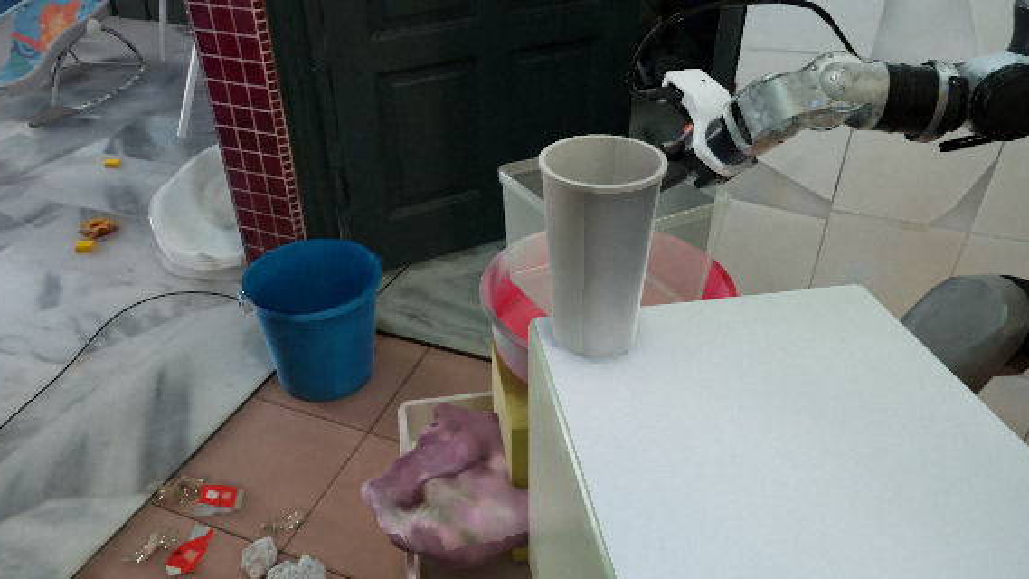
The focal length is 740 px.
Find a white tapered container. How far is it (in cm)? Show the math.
Position in the image: (585, 263)
Edges: (603, 136), (603, 357)
Size in the image = 357 - 136 = 221 px
True size: about 16.6 cm
Depth = focal length * true size / size in the image = 740 * 16.6 / 221 = 55.6 cm
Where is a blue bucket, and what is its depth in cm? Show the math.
Position in the image: (324, 277)
Edges: (299, 399), (313, 239)
Size in the image = sqrt((313 - 299)^2 + (399 - 239)^2) = 161 px
True size: about 35.0 cm
Depth = focal length * true size / size in the image = 740 * 35.0 / 161 = 160.9 cm
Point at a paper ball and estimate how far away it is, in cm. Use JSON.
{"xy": [252, 560], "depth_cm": 124.0}
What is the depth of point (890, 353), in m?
0.562
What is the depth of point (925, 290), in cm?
122.3
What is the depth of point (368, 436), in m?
1.499
